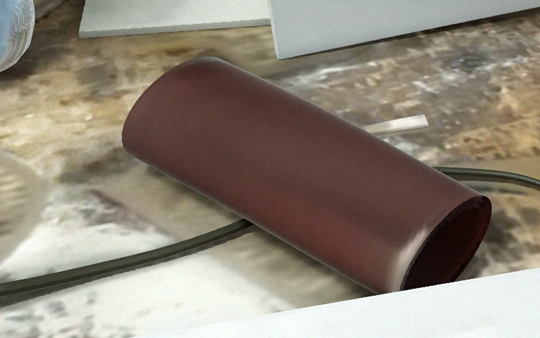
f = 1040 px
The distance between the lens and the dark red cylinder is 27.9 cm.
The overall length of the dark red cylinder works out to 10.9 cm.
